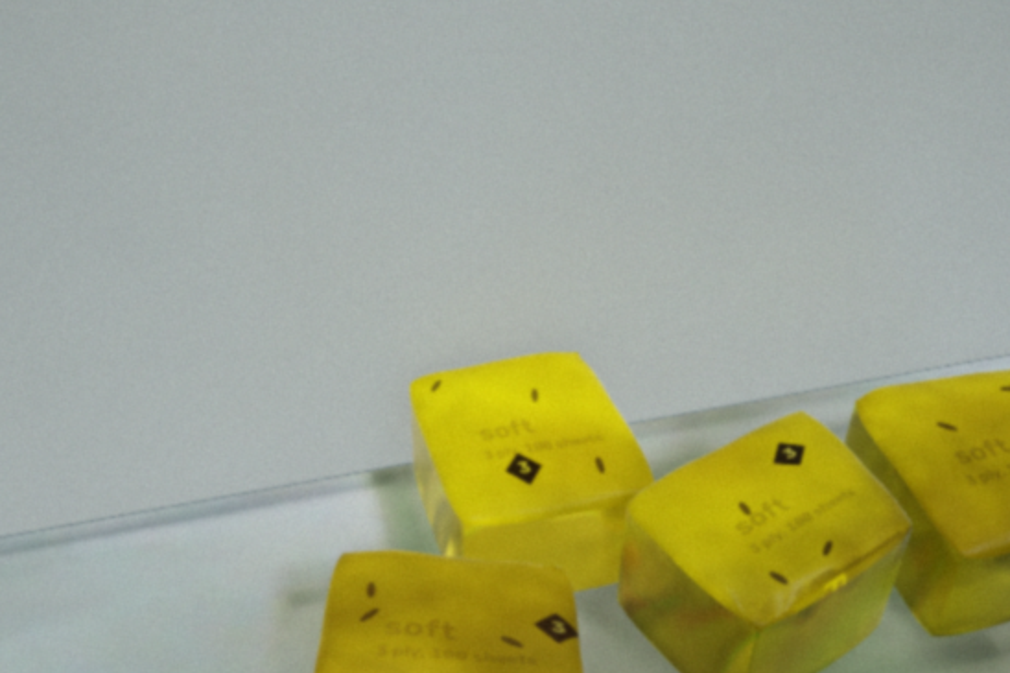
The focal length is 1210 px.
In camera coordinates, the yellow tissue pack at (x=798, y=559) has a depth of 50.9 cm.
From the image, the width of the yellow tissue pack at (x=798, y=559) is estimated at 12.7 cm.
